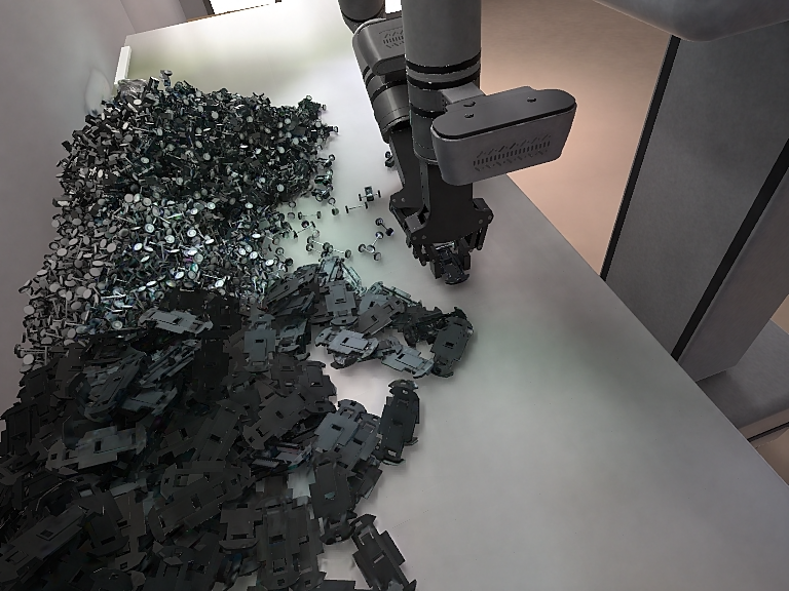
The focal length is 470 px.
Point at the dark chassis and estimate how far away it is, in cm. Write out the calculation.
Location: (454, 353)
Opposite edges: (434, 340), (463, 353)
Apparent size = sqrt((463 - 434)^2 + (353 - 340)^2) = 32 px
Actual size: about 3.0 cm
Depth = focal length * actual size / apparent size = 470 * 3.0 / 32 = 44.1 cm
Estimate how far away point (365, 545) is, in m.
0.343
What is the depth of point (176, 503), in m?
0.350
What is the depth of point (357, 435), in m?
0.396
